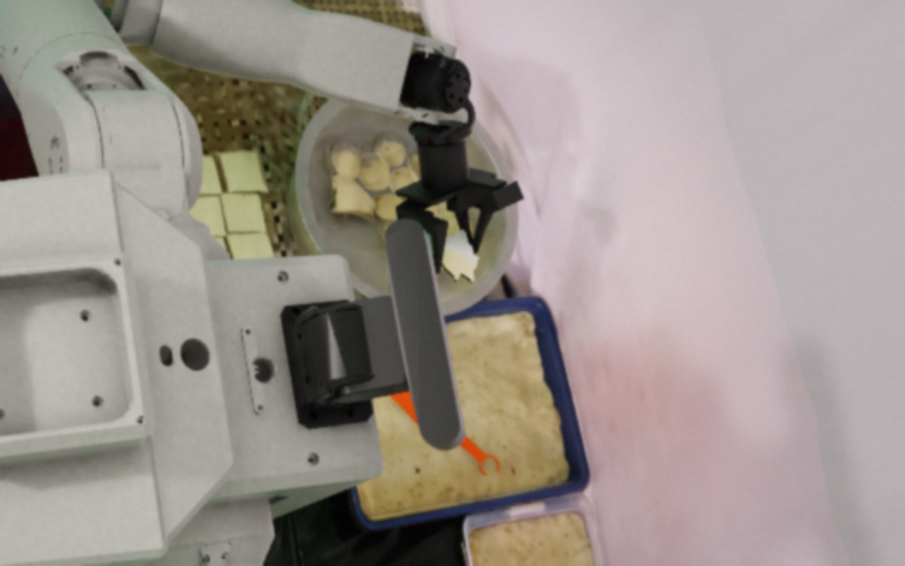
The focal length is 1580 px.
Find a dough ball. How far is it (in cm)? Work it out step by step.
Pixel: (376, 174)
Endpoints: (374, 152), (374, 191)
Apparent size = 191 - 152 = 39 px
True size ~ 5.2 cm
Depth = focal length * true size / apparent size = 1580 * 5.2 / 39 = 210.7 cm
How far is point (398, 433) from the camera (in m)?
2.066
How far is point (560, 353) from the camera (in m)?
2.181
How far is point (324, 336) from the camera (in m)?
1.186
